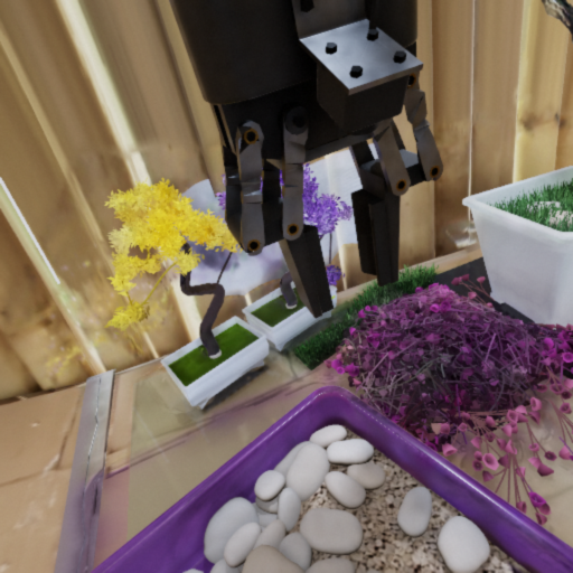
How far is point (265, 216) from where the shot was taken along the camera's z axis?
0.598 feet

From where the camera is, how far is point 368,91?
0.397 feet

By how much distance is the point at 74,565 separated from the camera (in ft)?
0.944

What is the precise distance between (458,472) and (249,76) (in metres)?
0.252

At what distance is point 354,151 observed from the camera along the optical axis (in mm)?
201

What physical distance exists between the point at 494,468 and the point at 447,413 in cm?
4.9

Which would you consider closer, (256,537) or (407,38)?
(407,38)

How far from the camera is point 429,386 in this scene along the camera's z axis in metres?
0.333

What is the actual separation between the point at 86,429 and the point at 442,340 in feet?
1.261

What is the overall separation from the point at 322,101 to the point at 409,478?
25.8 cm

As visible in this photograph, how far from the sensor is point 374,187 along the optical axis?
20.0cm

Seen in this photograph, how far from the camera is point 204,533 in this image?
0.270 m

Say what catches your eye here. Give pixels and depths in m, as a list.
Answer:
- flat grey strip [84,459]: 0.375 m
- yellow bonsai [193,369]: 0.406 m
- pebble [216,528]: 0.265 m
- purple tray [329,405]: 0.320 m

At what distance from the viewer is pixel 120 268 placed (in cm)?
32.1

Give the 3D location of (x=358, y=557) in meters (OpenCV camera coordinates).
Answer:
(0.044, 0.164, 0.230)

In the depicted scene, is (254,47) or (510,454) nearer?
(254,47)

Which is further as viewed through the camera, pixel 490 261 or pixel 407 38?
pixel 490 261

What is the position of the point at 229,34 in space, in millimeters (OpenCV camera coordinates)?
(-19, -85, 128)
